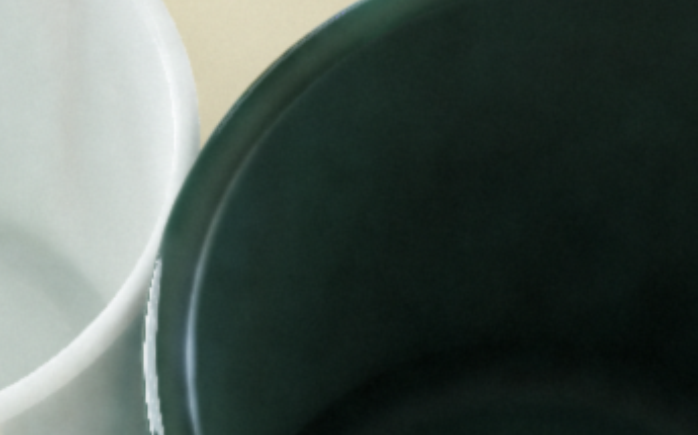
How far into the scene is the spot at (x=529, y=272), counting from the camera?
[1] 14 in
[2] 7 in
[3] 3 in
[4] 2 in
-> [1] 14 in
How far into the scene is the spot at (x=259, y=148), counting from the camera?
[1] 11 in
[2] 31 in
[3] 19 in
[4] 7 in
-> [1] 11 in
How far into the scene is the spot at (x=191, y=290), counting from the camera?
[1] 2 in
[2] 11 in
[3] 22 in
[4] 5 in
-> [2] 11 in
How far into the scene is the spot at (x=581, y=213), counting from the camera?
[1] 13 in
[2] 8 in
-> [1] 13 in
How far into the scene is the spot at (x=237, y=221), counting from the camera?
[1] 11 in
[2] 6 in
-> [1] 11 in
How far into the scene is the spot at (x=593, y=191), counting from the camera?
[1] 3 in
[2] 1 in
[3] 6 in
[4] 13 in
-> [4] 13 in
